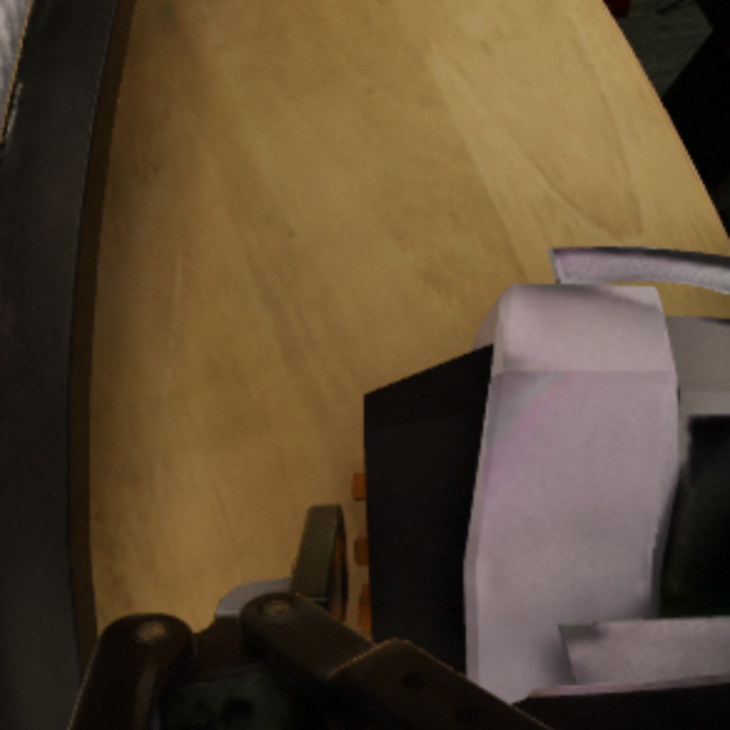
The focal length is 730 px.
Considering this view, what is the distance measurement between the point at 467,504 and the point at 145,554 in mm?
115

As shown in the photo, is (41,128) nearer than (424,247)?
Yes

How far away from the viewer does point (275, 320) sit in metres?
0.217

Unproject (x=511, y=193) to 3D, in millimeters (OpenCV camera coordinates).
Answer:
(45, -55, 221)

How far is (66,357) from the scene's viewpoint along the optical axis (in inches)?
6.25

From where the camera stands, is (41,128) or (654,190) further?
(654,190)

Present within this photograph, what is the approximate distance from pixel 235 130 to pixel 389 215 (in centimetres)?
5.8

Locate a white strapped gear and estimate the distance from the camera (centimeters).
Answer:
(691, 434), 12.9 centimeters

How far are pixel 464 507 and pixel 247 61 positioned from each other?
6.73 inches

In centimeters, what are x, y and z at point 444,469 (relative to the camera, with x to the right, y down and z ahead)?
(1.6, 2.0, 14.0)

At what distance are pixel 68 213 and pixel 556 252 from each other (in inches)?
4.45

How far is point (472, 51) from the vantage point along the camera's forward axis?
22.9 centimetres

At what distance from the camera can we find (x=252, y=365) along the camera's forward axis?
8.47 inches

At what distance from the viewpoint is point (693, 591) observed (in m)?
0.123

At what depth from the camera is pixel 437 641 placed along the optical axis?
0.136 meters

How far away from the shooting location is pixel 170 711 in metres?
0.094

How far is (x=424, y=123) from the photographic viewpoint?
0.225 m
